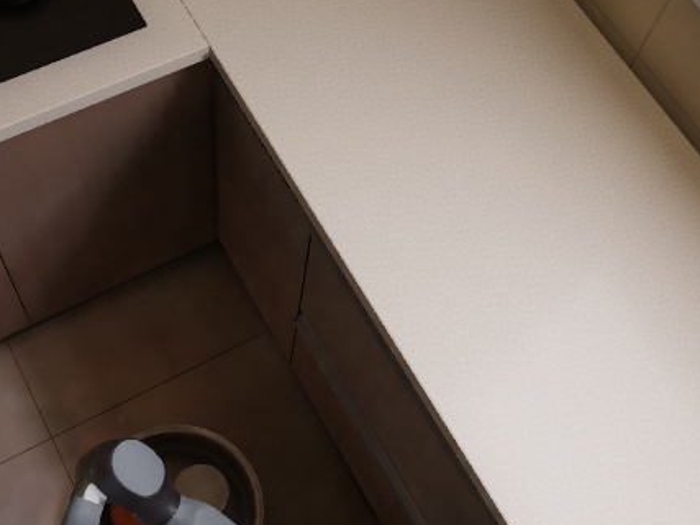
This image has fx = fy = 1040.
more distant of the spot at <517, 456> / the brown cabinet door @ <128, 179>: brown cabinet door @ <128, 179>
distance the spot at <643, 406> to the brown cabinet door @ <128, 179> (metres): 1.04
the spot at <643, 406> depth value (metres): 1.53
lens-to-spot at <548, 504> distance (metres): 1.45
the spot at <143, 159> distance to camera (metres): 1.96
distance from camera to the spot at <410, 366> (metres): 1.52
